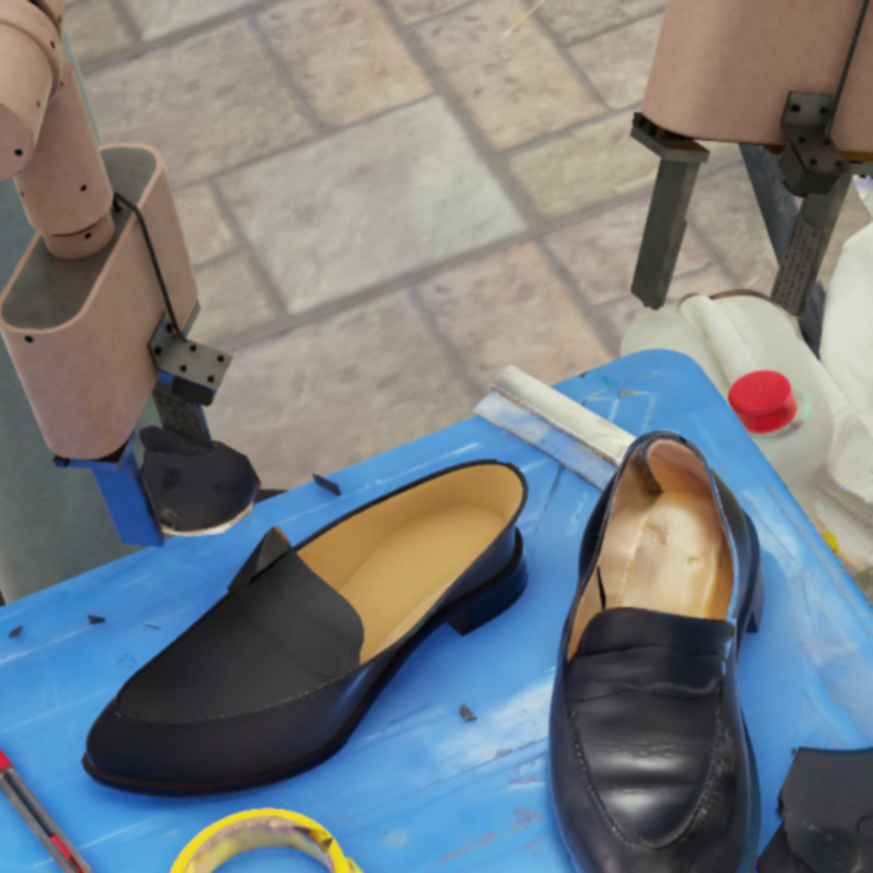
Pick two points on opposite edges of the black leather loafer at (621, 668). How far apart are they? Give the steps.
Physical size: about 9.5 cm
Edge pixels: (556, 668), (736, 670)
Size in pixels = sqrt((736 - 556)^2 + (670 - 668)^2) = 180 px
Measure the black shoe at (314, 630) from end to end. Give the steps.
Physical size: about 28.4 cm
Edge pixels: (124, 791), (513, 464)
Size in pixels = sqrt((513 - 124)^2 + (791 - 464)^2) = 508 px
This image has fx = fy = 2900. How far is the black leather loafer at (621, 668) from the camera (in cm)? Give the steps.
Depth = focal length * physical size / size in pixels = 2900 * 9.5 / 180 = 153.1 cm
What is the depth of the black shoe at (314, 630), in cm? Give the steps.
Depth = focal length * physical size / size in pixels = 2900 * 28.4 / 508 = 162.1 cm
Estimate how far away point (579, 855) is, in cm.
147.3
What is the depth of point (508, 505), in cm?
163.3
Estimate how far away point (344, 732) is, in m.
1.595
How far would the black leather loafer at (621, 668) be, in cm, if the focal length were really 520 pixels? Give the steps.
Depth = focal length * physical size / size in pixels = 520 * 9.5 / 180 = 27.4 cm
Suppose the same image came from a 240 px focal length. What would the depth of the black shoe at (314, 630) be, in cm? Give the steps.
Depth = focal length * physical size / size in pixels = 240 * 28.4 / 508 = 13.4 cm
